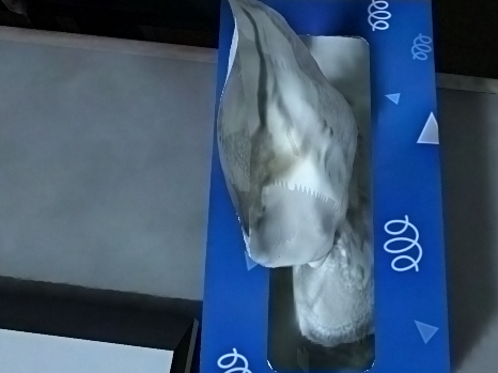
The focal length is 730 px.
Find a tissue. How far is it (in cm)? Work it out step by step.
Location: (271, 108)
Edges: (282, 266), (290, 27)
Span in pixels = √((290 - 282)² + (266 - 27)²) = 239 px
Real span ≈ 10.6 cm
Distance = focal length × real span / span in pixels = 730 × 10.6 / 239 = 32.4 cm
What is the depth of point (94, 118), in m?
0.479
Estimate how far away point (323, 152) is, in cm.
32.8
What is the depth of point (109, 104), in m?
0.482
